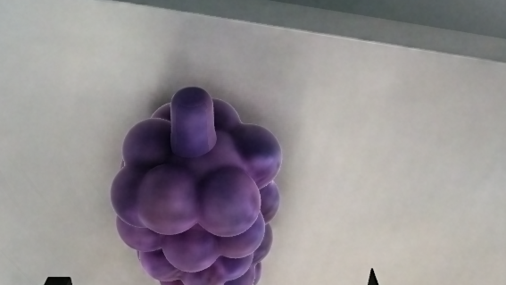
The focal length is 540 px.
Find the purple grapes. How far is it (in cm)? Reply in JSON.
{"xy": [202, 172], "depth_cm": 11.4}
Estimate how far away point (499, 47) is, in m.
0.143
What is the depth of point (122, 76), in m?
0.136
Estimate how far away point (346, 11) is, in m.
0.155
